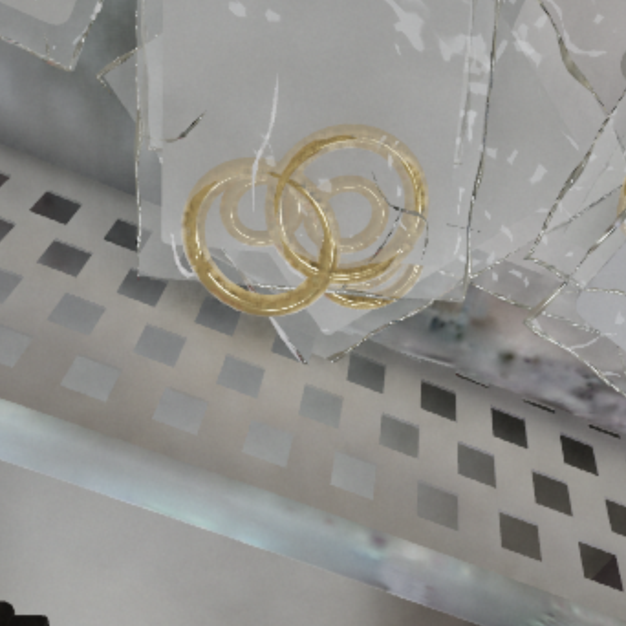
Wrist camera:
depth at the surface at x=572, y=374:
9.3 inches.
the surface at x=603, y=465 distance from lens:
9.2 inches.
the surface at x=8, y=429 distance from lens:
7.4 inches.
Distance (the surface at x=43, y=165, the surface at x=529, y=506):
4.3 inches.
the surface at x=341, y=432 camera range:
8.4 inches.
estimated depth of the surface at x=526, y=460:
8.9 inches.
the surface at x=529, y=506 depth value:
8.5 inches.
